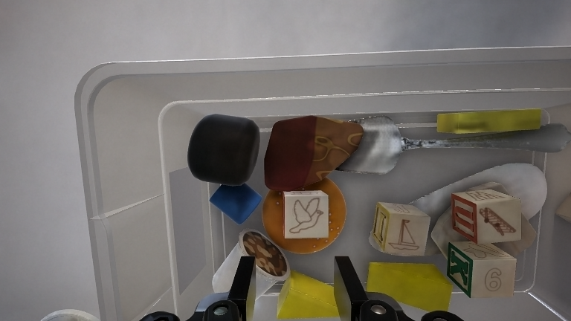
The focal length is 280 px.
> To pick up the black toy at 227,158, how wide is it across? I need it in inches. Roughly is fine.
2 in
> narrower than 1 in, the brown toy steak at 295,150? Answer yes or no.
no
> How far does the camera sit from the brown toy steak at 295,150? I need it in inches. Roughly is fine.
8 in
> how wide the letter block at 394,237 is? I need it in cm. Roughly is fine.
4 cm
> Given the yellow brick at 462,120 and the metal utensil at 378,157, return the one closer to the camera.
the yellow brick
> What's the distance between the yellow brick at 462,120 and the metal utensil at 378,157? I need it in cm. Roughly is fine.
6 cm
